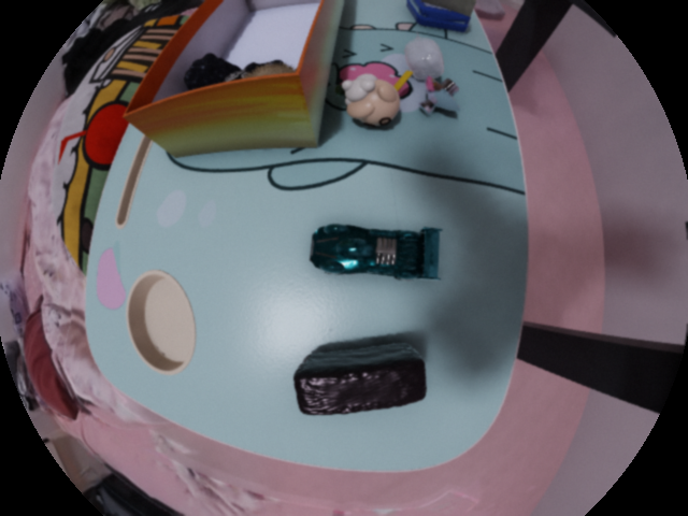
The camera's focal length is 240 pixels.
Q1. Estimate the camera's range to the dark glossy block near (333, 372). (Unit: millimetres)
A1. 102

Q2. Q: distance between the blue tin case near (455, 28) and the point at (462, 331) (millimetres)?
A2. 307

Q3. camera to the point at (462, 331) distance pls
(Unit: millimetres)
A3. 139

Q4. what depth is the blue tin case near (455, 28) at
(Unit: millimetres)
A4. 163

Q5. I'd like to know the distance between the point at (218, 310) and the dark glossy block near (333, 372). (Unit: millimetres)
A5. 92

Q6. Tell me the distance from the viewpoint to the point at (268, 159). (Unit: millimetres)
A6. 155

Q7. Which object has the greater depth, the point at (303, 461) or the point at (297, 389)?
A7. point at (303, 461)

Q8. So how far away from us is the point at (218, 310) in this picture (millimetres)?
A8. 145

